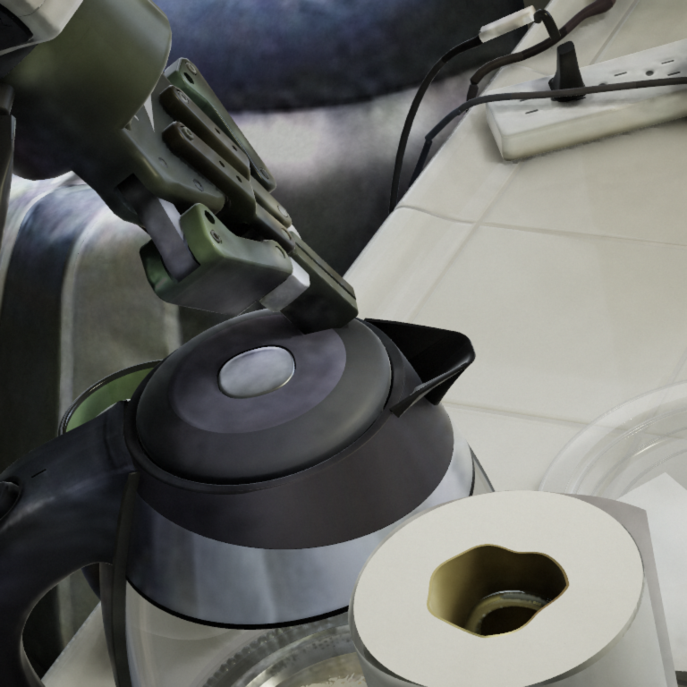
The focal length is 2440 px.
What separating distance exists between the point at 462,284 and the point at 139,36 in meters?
0.552

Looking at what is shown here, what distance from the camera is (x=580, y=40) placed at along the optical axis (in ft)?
4.909

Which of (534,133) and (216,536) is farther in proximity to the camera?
(534,133)

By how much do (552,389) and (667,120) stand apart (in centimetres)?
24.5

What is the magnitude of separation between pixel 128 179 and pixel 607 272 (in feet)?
1.794

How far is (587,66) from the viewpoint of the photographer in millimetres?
1424

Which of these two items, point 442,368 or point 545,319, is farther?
point 545,319

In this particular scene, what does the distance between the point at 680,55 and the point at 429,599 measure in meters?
0.773

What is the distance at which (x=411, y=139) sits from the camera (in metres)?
1.879

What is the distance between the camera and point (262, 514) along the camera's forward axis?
0.833 meters

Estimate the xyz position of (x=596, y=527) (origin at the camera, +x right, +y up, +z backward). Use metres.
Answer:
(0.074, -0.054, -0.710)

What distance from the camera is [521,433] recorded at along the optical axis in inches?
47.43

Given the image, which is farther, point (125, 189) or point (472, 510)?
point (125, 189)

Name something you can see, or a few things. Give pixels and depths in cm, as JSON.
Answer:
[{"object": "metal paper towel rack", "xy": [476, 613], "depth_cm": 72.0}]

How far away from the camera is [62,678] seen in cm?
111.8

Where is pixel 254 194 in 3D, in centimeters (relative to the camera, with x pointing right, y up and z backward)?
(-3.1, 5.2, -84.9)

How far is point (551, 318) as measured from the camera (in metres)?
1.275

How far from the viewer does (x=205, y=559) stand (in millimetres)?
845
